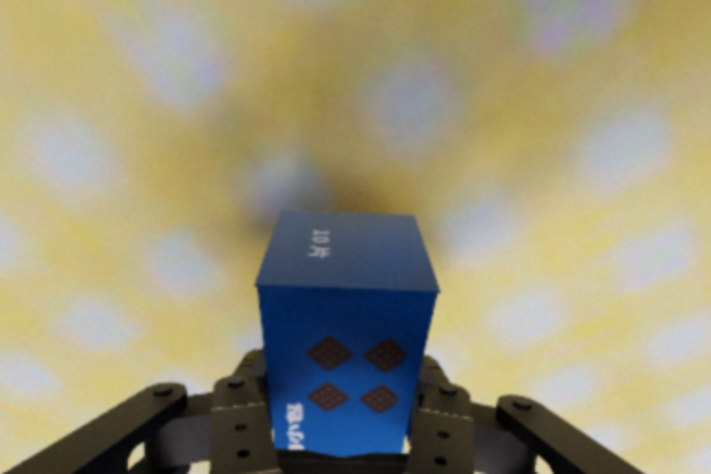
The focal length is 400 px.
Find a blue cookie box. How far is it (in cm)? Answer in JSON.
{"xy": [313, 269], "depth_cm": 10.4}
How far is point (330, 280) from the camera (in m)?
0.10
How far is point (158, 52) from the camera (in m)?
0.13
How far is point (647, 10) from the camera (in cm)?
12.4
